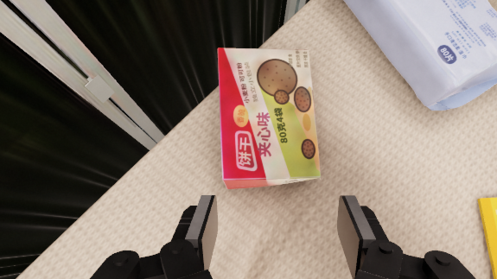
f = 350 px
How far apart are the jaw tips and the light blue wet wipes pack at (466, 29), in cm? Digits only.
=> 34
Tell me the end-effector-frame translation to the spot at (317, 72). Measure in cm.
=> right: 6, up: 2, forward: 29
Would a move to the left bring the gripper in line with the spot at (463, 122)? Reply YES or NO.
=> NO
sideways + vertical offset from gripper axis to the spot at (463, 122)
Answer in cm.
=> right: 23, down: 4
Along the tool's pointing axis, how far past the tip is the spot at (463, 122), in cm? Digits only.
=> 26
